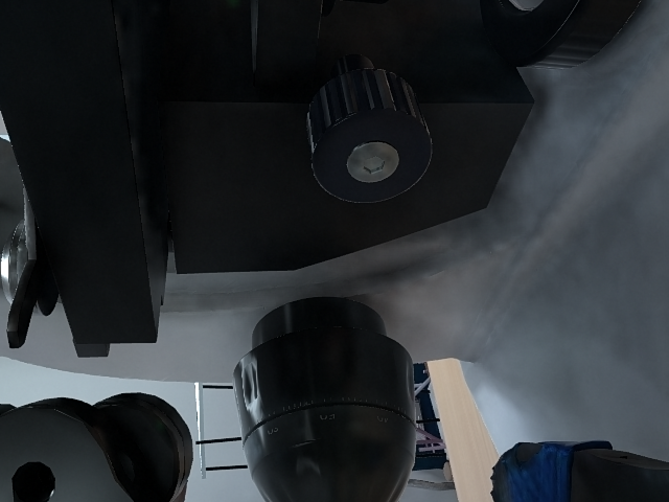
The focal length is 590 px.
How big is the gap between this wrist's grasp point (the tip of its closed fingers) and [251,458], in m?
0.026

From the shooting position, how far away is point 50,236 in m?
0.100

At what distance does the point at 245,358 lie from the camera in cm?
17.1

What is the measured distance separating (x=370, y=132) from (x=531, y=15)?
0.185 feet

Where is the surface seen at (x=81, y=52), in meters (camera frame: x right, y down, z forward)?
(-0.032, -0.025, 0.076)

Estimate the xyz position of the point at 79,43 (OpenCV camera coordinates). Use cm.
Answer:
(-3.2, -2.6, 7.5)

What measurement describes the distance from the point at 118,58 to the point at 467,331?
0.166 metres

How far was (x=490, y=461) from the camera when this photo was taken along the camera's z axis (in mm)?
347

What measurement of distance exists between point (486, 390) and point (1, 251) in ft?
0.586

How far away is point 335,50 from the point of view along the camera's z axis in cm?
14.7

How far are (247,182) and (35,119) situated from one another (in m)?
0.067

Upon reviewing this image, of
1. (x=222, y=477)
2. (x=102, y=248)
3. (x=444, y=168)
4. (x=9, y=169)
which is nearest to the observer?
(x=102, y=248)

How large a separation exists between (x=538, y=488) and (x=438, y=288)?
0.076 meters

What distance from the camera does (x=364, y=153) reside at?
110mm

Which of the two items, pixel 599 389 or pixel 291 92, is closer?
pixel 291 92

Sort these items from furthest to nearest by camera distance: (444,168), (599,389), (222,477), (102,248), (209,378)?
(222,477), (209,378), (599,389), (444,168), (102,248)

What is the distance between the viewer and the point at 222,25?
0.148 metres

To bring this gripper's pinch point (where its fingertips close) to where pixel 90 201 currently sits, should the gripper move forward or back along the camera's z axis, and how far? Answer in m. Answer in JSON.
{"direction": "back", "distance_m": 0.058}

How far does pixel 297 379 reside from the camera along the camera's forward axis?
0.516 ft

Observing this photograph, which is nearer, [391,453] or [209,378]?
[391,453]

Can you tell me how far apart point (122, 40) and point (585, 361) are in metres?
0.154

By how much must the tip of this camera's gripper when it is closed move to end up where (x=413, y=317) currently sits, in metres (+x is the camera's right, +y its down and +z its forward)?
(0.025, -0.035, 0.051)

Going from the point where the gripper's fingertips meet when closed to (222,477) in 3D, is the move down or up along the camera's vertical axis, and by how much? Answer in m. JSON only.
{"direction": "down", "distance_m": 0.535}

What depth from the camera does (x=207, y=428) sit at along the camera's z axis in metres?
1.798

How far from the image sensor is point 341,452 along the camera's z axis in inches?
5.84

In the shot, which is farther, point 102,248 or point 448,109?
point 448,109

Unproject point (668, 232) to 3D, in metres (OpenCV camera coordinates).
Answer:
(0.083, -0.005, 0.148)
